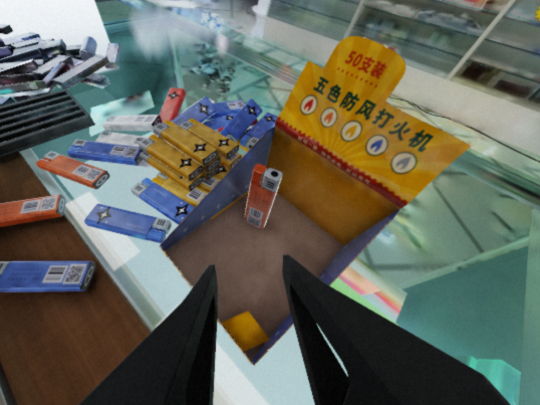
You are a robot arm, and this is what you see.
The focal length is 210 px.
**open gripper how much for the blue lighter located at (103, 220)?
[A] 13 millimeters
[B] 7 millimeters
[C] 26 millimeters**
[C] 26 millimeters

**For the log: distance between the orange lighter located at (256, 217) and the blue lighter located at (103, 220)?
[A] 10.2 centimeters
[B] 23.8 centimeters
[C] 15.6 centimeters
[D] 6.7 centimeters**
[C] 15.6 centimeters

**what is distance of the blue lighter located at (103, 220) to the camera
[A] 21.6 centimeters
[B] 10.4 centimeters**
[A] 21.6 centimeters

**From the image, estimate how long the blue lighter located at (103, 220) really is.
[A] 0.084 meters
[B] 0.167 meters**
[A] 0.084 meters

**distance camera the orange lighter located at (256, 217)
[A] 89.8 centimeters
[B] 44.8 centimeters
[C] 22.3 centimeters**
[C] 22.3 centimeters

